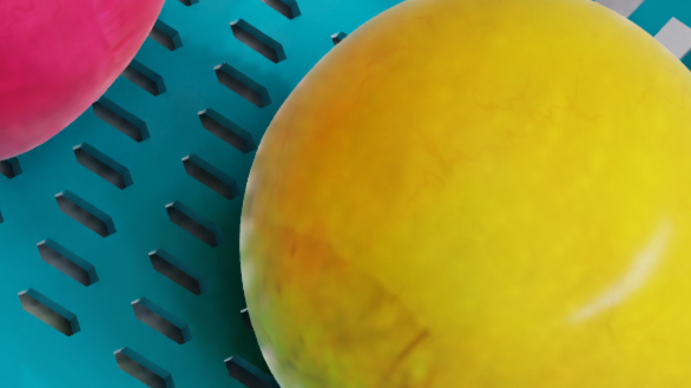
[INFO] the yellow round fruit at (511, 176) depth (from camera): 56.6 cm
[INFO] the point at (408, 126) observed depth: 57.1 cm
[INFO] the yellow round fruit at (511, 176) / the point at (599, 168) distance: 1.1 cm
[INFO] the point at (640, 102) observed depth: 57.6 cm
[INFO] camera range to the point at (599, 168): 56.9 cm
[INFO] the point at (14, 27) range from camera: 54.6 cm
